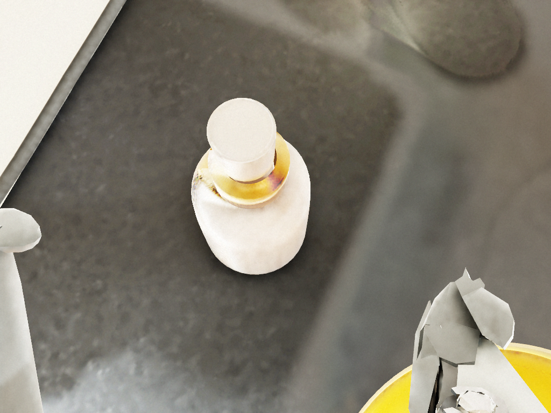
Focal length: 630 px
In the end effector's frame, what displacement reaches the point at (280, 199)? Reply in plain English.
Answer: 1.0 centimetres right, 1.1 centimetres up and 3.6 centimetres forward from the fingertips.
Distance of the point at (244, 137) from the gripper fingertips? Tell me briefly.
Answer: Around 3.7 centimetres to the point at (244, 137).
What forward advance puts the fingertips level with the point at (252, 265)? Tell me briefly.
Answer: Looks like 5.9 centimetres.
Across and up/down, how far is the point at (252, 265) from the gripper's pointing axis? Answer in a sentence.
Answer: To center the point at (252, 265) on the tool axis, the gripper moves 0.1 centimetres right and 2.2 centimetres down.
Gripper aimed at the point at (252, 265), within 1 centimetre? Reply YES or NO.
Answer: NO
